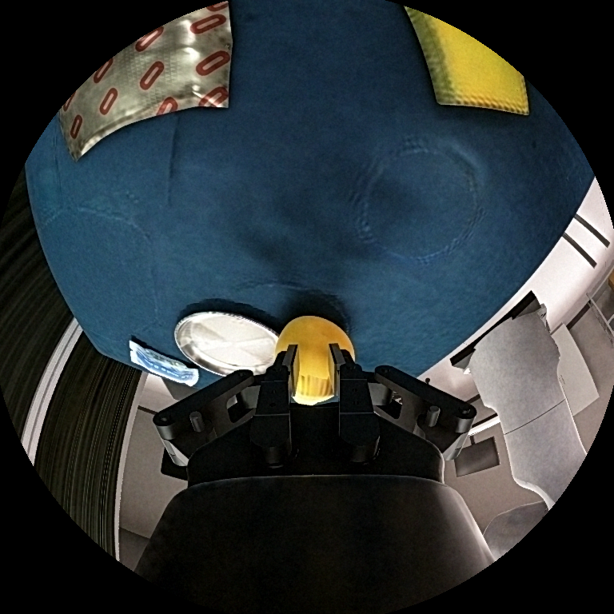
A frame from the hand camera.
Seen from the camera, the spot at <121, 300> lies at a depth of 19.4 centimeters.
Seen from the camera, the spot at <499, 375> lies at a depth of 20.5 centimeters.
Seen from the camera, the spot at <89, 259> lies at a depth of 14.8 centimeters.
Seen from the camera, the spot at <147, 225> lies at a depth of 13.4 centimeters.
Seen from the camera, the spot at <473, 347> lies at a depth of 25.6 centimeters.
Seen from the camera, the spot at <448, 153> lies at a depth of 9.8 centimeters.
